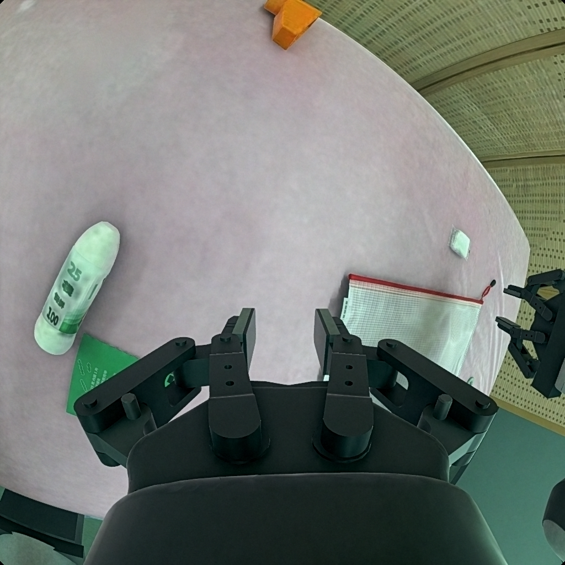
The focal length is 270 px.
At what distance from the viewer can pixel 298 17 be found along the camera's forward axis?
187 mm

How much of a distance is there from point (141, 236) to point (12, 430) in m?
0.27

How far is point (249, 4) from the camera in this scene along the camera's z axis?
19.1cm

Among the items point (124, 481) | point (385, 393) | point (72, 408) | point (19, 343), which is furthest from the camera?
point (124, 481)

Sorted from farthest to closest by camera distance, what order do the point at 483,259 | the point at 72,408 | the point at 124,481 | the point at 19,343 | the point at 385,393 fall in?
1. the point at 483,259
2. the point at 124,481
3. the point at 72,408
4. the point at 19,343
5. the point at 385,393

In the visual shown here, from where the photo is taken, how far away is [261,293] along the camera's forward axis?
25.2 centimetres

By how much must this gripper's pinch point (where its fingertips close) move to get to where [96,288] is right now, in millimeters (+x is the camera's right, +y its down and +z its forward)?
(-142, -21, 21)

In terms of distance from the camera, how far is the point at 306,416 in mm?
69

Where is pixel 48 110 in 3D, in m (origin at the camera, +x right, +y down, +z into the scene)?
(-0.208, -0.153, 0.144)

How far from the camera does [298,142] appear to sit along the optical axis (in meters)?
0.24

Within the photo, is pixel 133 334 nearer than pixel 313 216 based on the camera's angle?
Yes

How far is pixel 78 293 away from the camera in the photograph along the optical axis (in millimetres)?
159

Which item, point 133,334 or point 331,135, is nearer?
point 133,334

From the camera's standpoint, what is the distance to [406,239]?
0.32 m

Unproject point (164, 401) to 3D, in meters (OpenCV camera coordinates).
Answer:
(-0.044, 0.044, 0.088)

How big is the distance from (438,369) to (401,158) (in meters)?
0.30

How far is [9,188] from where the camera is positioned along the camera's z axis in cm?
14.3

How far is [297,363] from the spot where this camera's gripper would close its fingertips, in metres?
0.14

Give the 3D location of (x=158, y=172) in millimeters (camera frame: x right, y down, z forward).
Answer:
(-103, -91, 199)

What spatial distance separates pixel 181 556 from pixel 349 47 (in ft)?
1.33

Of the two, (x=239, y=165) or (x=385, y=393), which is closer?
(x=385, y=393)

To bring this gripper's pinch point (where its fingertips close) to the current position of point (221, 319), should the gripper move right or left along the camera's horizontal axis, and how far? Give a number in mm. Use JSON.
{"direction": "left", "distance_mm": 57}

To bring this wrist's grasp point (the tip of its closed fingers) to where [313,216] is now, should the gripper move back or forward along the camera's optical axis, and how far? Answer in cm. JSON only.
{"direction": "forward", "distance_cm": 10.9}

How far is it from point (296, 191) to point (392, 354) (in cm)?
19.2

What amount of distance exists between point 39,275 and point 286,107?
0.28 metres

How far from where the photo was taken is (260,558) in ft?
0.05

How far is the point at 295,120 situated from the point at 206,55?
11.3cm
